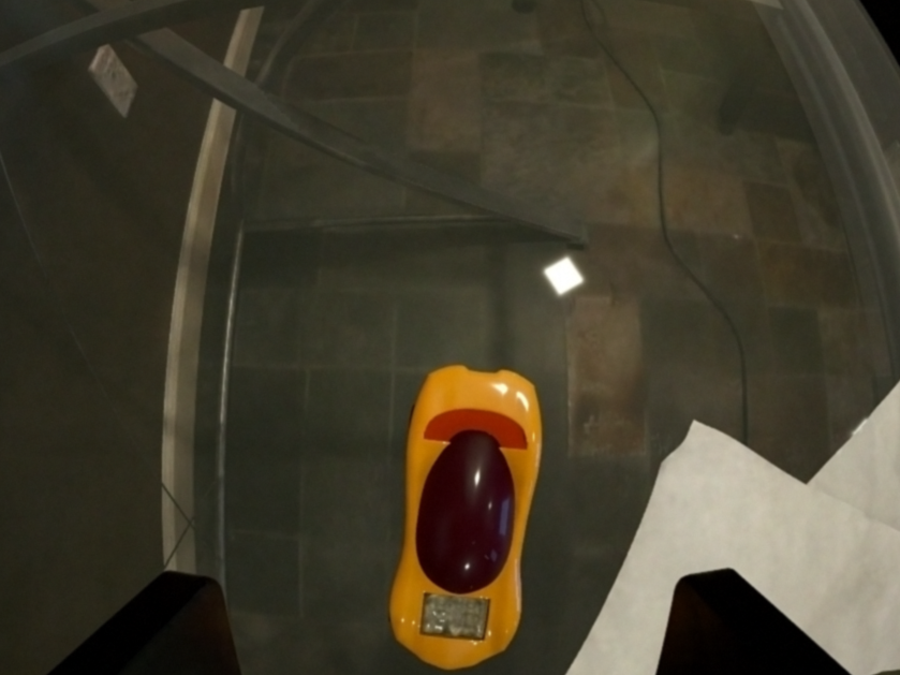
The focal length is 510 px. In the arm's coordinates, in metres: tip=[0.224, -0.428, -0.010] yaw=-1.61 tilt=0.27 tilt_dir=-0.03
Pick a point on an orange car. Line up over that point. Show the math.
Orange car: at (459, 557)
Where the gripper would land: (449, 576)
Error right in the picture ~ 0.002 m
Error up in the picture ~ 0.004 m
Picture right, in the arm's axes = (cos(yaw), sin(yaw)) = (cos(-1.61), sin(-1.61)) = (-0.039, -0.999)
Picture up, in the arm's axes = (-sin(yaw), cos(yaw)) = (0.999, -0.039)
Move = error right * picture right + error up * picture up = 0.002 * (-0.039, -0.999) + 0.004 * (0.999, -0.039) = (0.004, -0.002) m
New position = tip + move = (0.224, -0.428) + (0.004, -0.002) = (0.228, -0.430) m
Distance to move = sqrt(0.004**2 + (-0.002)**2) = 0.004 m
Lined up before the move (within 0.02 m)? 0.004 < 0.02, so yes
